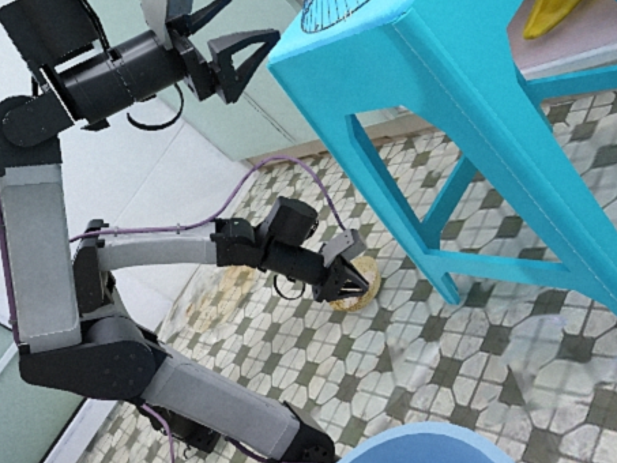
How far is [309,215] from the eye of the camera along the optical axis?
3.443 feet

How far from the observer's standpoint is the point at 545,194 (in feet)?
1.979

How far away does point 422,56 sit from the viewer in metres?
0.551

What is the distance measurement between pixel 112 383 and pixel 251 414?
0.566 feet

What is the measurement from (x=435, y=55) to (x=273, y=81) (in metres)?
0.913

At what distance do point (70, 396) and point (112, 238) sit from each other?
719 millimetres

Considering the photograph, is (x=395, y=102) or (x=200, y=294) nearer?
(x=395, y=102)

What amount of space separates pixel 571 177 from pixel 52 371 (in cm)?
53.6

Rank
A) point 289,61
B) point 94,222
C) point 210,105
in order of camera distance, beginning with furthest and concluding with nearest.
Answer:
point 210,105
point 94,222
point 289,61

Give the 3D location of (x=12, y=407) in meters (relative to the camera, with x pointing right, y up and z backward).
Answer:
(-0.666, -0.398, -1.508)

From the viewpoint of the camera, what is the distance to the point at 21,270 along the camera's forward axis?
62.2 cm

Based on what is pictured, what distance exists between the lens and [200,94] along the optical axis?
0.646m

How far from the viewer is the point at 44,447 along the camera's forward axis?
154.4cm

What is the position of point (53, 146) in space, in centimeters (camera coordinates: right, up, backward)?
(-23.3, 7.8, -60.4)

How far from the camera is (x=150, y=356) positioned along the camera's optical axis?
66.8cm

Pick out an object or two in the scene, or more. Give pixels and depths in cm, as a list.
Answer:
- blue plastic stool (458, 33): 55.9 cm

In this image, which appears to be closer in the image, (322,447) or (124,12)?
(322,447)

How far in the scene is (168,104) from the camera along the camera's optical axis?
5.860ft
